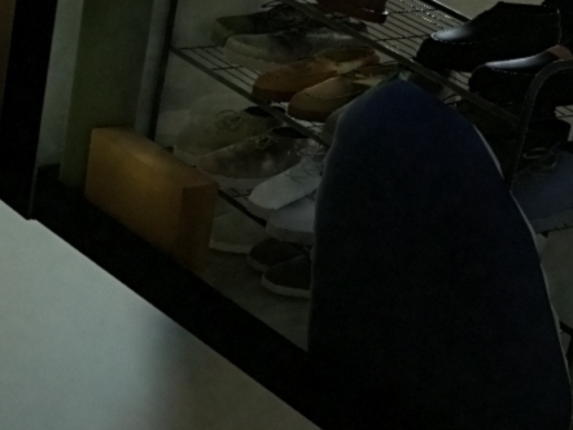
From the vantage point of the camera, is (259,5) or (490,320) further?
(259,5)

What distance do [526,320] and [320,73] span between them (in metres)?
0.856

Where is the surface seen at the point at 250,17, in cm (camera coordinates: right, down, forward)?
(-6.9, -38.0, 336.3)

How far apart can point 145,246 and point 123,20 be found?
1.326 ft

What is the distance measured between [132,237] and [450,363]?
29.59 inches

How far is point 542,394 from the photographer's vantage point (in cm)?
249.2

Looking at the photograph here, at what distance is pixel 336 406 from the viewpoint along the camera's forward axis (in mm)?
2727

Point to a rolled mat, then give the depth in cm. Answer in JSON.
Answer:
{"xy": [97, 82], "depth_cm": 312.8}

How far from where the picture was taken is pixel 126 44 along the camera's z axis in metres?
3.106

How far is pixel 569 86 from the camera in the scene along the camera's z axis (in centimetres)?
278.1

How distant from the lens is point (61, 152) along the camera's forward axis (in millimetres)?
3298

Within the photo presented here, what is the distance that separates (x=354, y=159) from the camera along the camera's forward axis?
8.707 feet

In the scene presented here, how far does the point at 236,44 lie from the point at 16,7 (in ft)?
1.369

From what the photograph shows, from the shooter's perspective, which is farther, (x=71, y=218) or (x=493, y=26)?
(x=71, y=218)

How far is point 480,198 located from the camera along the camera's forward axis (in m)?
2.527

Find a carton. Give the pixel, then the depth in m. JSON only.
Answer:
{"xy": [131, 163], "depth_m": 3.060}

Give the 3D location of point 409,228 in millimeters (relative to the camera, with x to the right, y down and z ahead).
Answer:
(181, 20, 2581)

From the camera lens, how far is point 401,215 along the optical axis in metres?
2.588

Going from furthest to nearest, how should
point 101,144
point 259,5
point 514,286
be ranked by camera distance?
point 259,5
point 101,144
point 514,286
